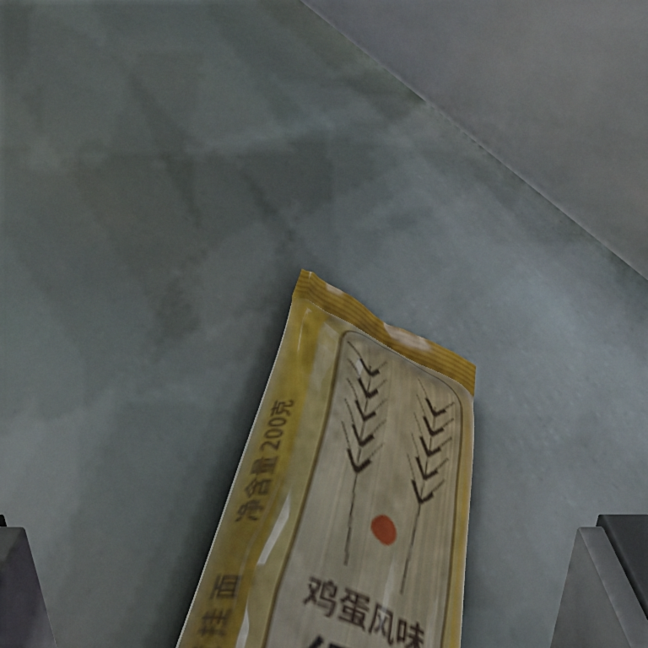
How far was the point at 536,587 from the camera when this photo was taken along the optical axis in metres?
0.237

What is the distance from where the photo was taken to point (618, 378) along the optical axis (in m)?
0.322

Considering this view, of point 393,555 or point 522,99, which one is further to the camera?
point 522,99

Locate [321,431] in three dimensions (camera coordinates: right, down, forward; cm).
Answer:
(-0.1, 3.2, 21.0)

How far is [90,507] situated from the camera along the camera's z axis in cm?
20.1

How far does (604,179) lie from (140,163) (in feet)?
0.786

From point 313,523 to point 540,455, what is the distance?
12.1 centimetres

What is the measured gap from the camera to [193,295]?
10.38 inches

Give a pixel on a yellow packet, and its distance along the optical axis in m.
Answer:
(339, 465), 0.207 m

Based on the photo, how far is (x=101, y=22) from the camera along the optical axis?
1.157 ft

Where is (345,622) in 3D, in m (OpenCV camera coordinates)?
(0.005, 0.076, 0.180)

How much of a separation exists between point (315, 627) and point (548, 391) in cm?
16.3

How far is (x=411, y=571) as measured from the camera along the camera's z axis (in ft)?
0.657

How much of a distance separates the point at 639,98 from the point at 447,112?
108 millimetres

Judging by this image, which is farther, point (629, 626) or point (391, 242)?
point (391, 242)

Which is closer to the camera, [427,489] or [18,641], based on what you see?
[18,641]

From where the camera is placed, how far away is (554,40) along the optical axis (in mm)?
360

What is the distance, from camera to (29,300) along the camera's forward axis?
0.237 metres
